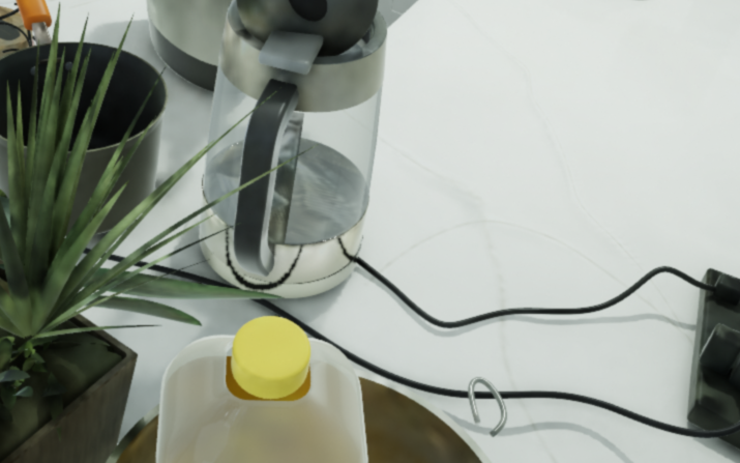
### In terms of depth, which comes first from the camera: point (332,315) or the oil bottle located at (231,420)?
the oil bottle located at (231,420)

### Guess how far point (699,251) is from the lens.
approx. 97.3 cm

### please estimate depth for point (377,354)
approx. 79.9 cm

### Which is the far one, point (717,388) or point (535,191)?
point (535,191)

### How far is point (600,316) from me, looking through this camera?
approx. 87.9 cm

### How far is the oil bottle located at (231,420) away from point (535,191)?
approx. 61.9 cm

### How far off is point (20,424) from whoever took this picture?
approx. 53.7 cm

